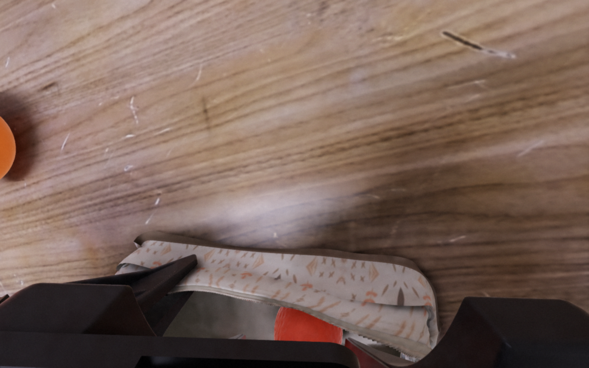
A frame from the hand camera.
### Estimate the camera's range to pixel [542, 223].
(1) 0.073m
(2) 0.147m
(2) 0.147m

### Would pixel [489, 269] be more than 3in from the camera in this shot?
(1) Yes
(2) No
(1) Yes

